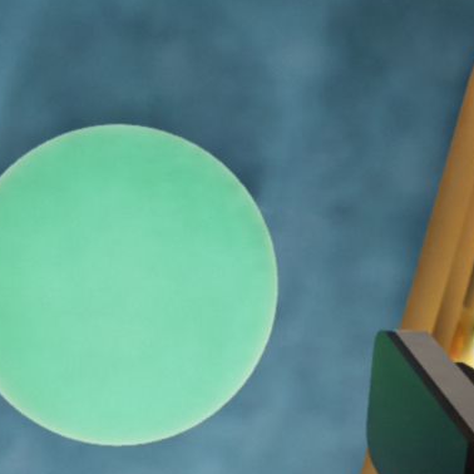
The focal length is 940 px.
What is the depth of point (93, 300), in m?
0.158
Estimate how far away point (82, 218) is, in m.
0.162
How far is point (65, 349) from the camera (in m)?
0.160
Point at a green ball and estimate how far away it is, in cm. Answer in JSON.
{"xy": [94, 256], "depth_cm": 15.9}
